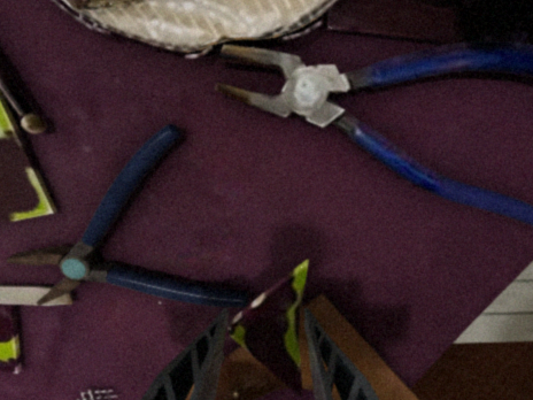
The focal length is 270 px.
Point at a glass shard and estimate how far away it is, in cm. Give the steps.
Position in the image: (280, 308)
Edge pixels: (227, 324), (299, 328)
Span in pixels = √((299 − 227)² + (328 − 324)²) = 72 px
Real span ≈ 3.4 cm
Depth = focal length × real span / span in pixels = 270 × 3.4 / 72 = 12.8 cm
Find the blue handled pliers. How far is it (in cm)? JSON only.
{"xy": [316, 84], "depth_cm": 11.8}
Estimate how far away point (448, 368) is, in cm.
120.5
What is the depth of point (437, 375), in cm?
121.7
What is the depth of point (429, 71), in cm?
11.8
